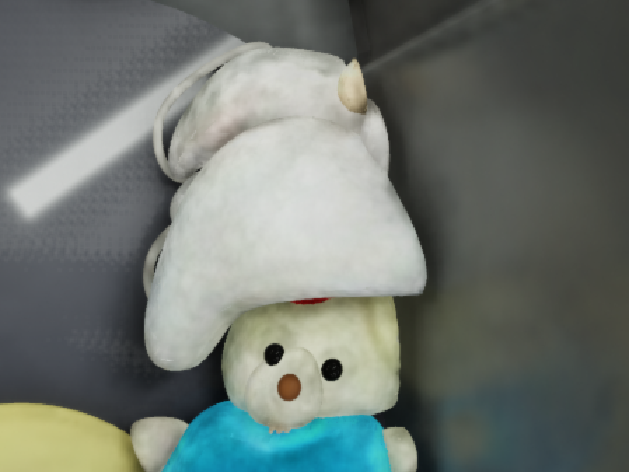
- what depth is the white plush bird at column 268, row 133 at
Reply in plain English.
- Maybe 16.0 cm.
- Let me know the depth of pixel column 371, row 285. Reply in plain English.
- Looks like 15.7 cm.
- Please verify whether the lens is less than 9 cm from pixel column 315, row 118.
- nope
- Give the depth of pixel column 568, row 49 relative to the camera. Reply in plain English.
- The depth is 11.7 cm.
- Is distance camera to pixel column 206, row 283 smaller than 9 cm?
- nope
